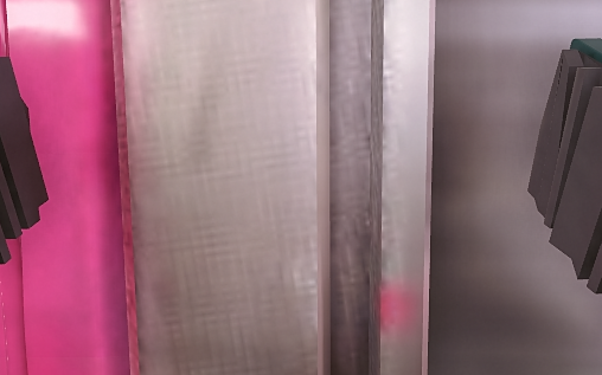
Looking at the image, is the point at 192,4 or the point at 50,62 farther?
the point at 50,62

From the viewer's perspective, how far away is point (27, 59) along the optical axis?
0.097 meters

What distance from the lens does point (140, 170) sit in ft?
0.249

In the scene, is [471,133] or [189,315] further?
[471,133]

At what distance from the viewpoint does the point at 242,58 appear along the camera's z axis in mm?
74

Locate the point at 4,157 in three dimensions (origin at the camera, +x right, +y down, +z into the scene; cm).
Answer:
(-3.9, -0.4, 7.3)

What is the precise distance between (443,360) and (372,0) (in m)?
0.072

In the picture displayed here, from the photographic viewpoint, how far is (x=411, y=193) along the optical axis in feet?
0.249

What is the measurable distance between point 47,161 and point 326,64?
0.182ft

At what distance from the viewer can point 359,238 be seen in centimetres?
8.3

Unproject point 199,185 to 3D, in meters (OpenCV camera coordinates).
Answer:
(-0.014, 0.000, 0.076)

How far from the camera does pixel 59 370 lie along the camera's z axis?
10.5 cm

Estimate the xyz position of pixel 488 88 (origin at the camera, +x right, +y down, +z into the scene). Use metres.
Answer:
(0.035, -0.019, 0.103)

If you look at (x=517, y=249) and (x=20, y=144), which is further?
(x=517, y=249)

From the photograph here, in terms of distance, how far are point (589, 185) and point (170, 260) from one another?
5.6 cm

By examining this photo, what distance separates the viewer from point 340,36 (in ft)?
0.259

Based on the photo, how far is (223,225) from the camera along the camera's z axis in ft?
0.252

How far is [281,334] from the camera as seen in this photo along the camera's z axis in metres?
0.079

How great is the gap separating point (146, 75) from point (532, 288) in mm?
83

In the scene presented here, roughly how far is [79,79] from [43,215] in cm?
2.6

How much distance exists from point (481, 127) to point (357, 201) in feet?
0.120
